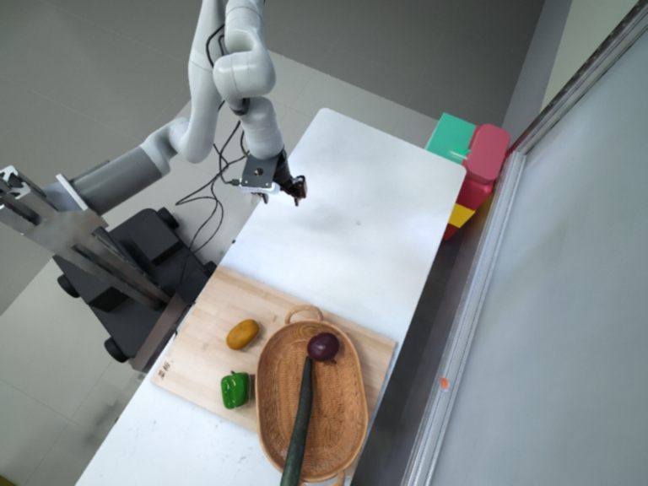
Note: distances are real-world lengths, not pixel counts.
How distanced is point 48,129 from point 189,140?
1547mm

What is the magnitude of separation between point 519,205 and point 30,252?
2.054 m

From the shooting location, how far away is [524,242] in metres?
1.041

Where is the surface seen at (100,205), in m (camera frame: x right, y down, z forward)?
(-0.517, -0.087, 0.814)

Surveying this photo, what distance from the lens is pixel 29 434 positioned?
4.356ft

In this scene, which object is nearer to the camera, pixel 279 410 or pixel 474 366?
pixel 279 410

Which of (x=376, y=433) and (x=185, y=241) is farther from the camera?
(x=185, y=241)

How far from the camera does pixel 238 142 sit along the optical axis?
192.5 centimetres

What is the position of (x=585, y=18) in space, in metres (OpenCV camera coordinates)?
(1.115, -0.953, 1.496)

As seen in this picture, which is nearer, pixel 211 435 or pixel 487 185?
pixel 211 435

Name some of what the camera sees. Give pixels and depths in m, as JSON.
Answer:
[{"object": "green bell pepper", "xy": [238, 383], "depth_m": 0.870}, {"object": "purple onion", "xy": [323, 349], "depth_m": 0.892}, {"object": "dark green cucumber", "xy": [293, 465], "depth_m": 0.775}, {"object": "yellow-brown potato", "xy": [245, 334], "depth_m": 0.931}]

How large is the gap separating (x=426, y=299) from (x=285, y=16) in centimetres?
205.1

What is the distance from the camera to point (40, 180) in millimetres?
1744

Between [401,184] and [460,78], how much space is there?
1.438 m

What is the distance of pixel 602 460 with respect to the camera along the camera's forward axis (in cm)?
48.5

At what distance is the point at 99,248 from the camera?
0.921 m

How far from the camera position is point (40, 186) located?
1.733 meters

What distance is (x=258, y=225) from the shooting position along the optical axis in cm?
114.0
